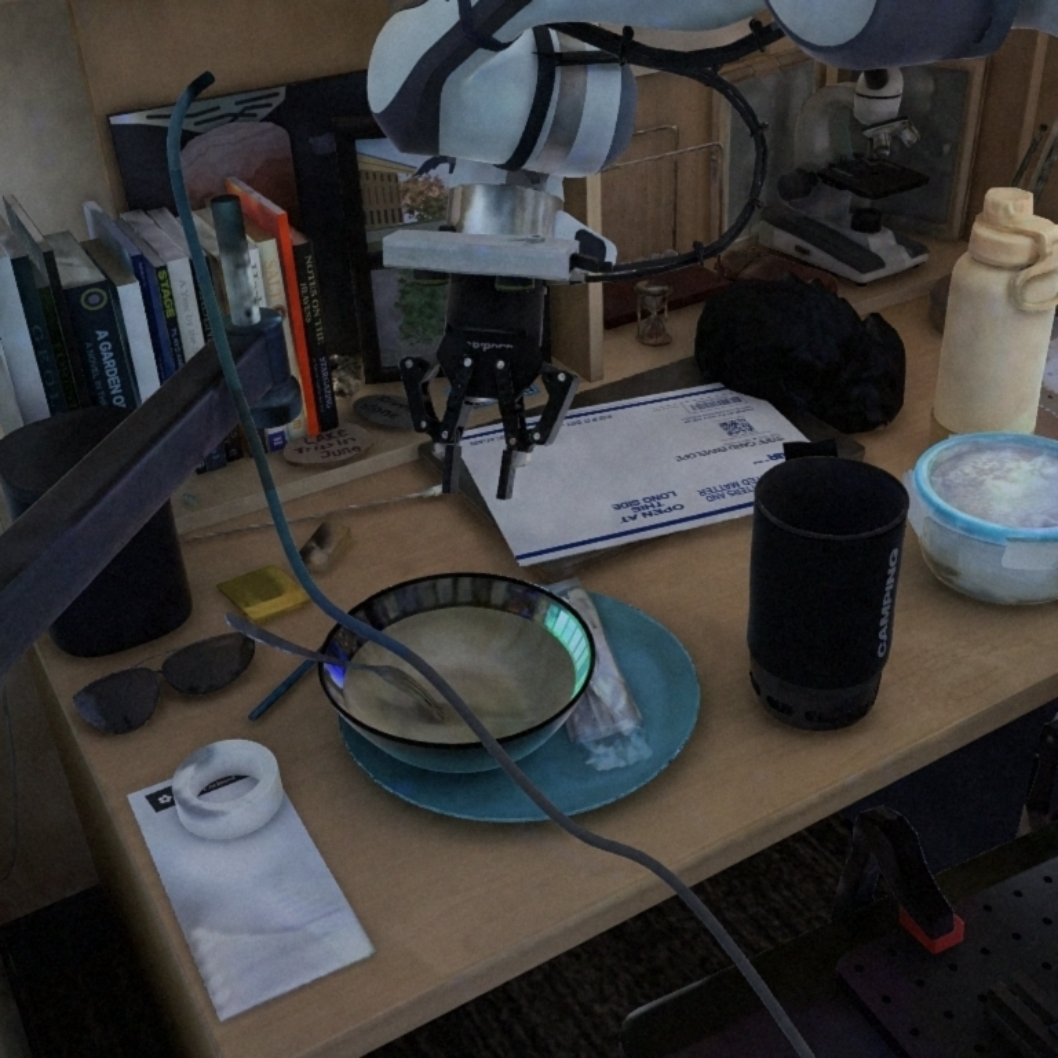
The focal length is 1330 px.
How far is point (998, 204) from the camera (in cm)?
112.8
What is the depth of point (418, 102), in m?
0.841
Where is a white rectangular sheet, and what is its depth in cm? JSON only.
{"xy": [234, 922], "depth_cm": 84.1}
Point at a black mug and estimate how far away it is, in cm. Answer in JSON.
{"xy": [820, 599], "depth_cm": 89.2}
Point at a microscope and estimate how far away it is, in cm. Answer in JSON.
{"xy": [812, 188], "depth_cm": 162.5}
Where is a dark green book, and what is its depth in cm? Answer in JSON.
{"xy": [50, 318], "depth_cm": 113.2}
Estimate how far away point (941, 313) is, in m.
1.488
